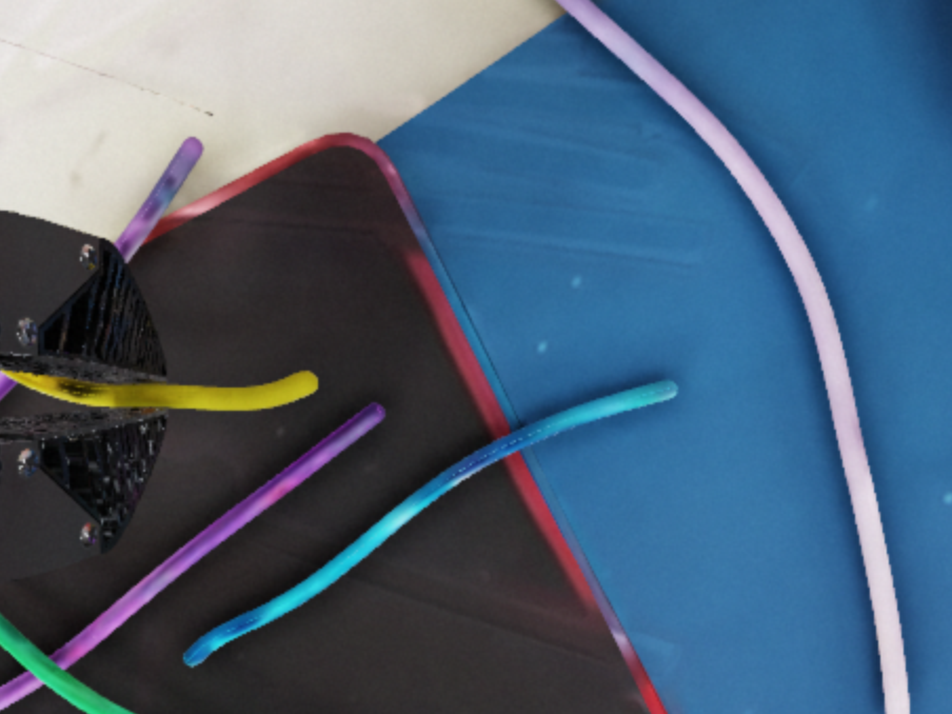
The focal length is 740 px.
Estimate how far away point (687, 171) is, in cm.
22.3
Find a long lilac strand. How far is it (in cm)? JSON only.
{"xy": [712, 129], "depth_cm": 21.5}
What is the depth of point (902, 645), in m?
0.220
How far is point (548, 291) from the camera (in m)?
0.230
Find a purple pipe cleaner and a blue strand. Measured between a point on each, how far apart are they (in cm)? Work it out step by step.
Purple pipe cleaner: pixel (66, 658), depth ≈ 23.6 cm
Blue strand: pixel (365, 544), depth ≈ 22.8 cm
Offset across the image ≈ 10.4 cm
Depth offset = 23.6 - 22.8 = 0.8 cm
Total distance = √(offset across the image² + depth offset²) = √(10.4² + 0.8²) = 10.4 cm
